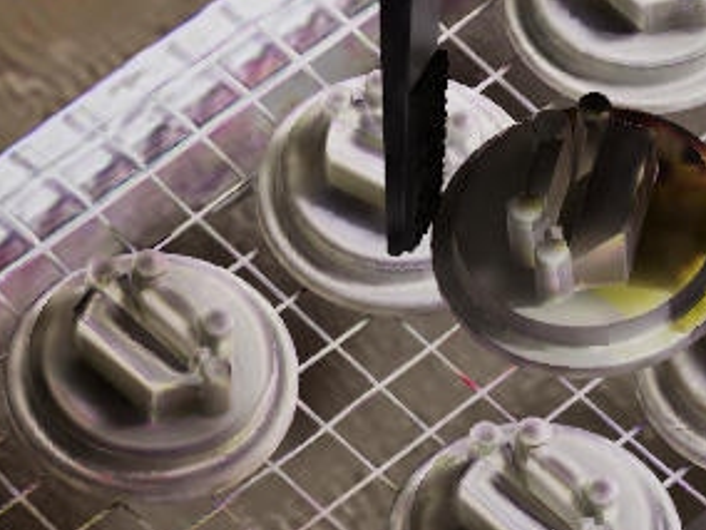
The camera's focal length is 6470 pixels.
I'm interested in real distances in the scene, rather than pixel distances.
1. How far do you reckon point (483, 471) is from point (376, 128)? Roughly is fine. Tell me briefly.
approx 0.1 meters
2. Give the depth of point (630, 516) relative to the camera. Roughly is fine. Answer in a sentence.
Point (630, 516) sits about 1.5 meters away.
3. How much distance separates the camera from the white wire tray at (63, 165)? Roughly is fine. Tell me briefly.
Approximately 1.5 meters.
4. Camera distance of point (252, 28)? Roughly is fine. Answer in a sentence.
It's about 1.5 meters away.
